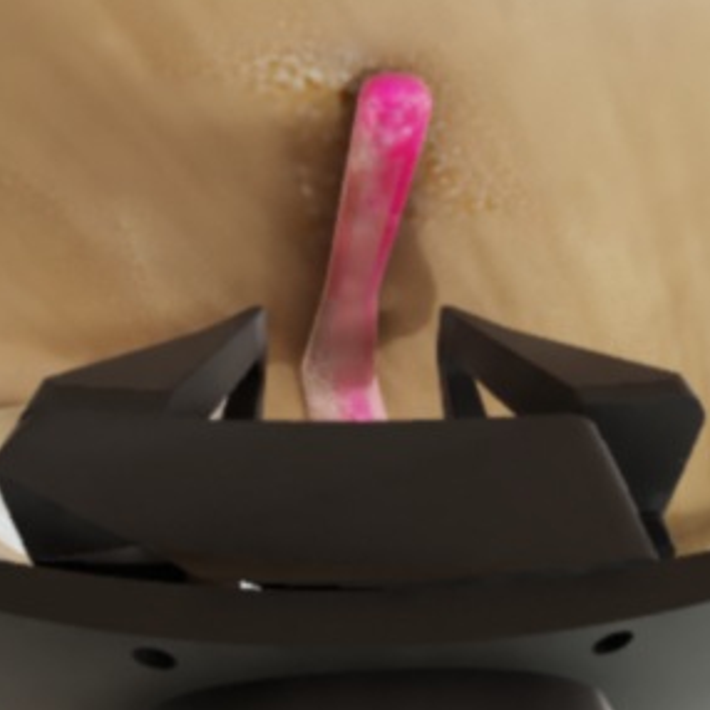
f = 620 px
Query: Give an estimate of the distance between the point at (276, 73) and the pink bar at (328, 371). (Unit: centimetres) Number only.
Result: 7.7
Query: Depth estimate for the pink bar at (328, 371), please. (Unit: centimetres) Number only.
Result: 15.8
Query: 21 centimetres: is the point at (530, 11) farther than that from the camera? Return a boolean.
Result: false
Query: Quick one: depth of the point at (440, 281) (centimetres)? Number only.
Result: 14.8
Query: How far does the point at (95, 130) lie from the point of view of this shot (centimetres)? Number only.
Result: 11.3
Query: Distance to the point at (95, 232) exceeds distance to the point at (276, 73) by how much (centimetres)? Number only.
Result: 2.7
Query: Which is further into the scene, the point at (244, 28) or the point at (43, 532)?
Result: point at (244, 28)
